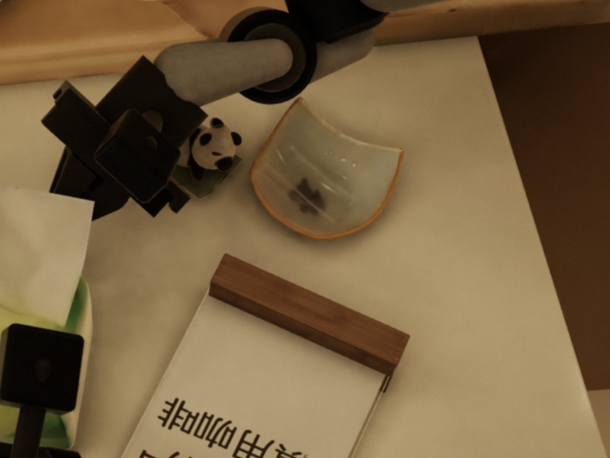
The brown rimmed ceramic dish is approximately 94mm in width.
